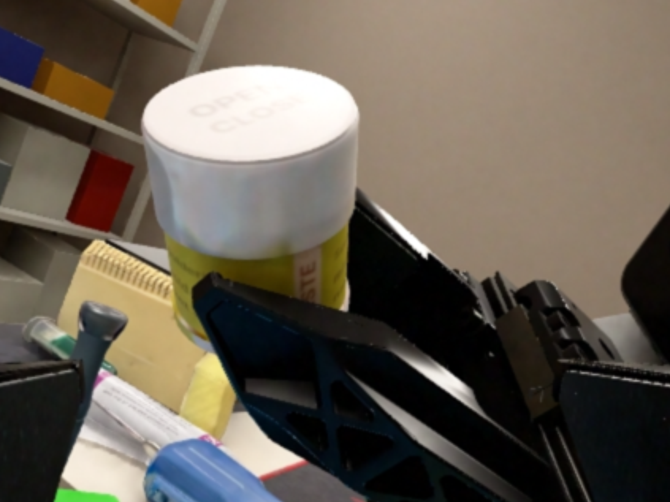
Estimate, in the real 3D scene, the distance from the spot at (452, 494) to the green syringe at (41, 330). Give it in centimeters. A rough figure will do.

A string stretched from the spot at (452, 494) to the green syringe at (41, 330) would measure 45 centimeters.

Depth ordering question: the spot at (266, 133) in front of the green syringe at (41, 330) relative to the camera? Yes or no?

Yes.

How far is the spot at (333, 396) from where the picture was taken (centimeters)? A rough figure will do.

The spot at (333, 396) sits 12 centimeters from the camera.

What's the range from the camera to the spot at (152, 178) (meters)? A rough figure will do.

From the lens, the spot at (152, 178) is about 0.11 meters away.

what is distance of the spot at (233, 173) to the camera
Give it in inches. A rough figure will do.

The estimated depth of the spot at (233, 173) from the camera is 4 inches.

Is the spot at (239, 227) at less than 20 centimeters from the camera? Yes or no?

Yes.

